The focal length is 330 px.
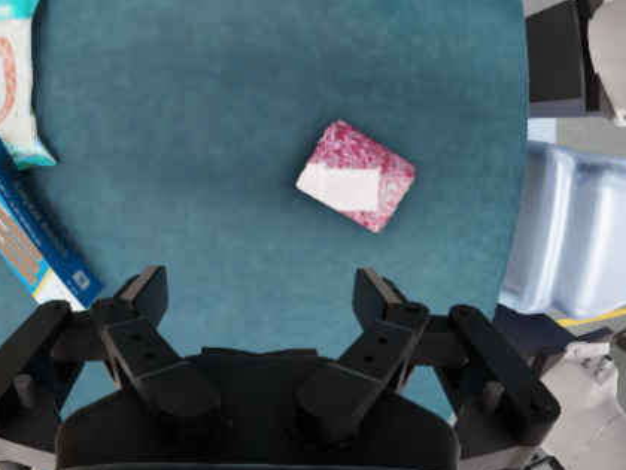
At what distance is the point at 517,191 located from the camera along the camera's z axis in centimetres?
32.6

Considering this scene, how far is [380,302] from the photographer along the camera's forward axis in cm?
11.7

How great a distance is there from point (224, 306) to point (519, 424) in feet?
0.97

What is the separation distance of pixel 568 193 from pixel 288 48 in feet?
1.41

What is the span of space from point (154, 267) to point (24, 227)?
0.21m

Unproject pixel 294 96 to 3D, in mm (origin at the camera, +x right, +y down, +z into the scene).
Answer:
(-14, -120, 271)

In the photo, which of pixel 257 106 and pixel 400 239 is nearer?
pixel 257 106

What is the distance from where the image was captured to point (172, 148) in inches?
10.62

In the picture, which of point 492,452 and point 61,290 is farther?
point 61,290

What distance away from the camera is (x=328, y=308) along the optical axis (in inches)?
13.07

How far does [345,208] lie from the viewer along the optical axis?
28.6cm

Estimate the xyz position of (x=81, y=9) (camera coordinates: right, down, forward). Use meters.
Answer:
(-0.225, -0.222, 0.214)

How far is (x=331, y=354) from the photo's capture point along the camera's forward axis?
1.146 feet

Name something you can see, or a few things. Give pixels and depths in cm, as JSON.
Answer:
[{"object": "blue cookie box", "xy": [58, 273], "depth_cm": 24.3}]

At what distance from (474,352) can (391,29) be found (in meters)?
0.29

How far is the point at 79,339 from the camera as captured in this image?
0.09 metres

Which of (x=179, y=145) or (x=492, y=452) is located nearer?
(x=492, y=452)

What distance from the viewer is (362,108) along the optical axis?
0.28 metres
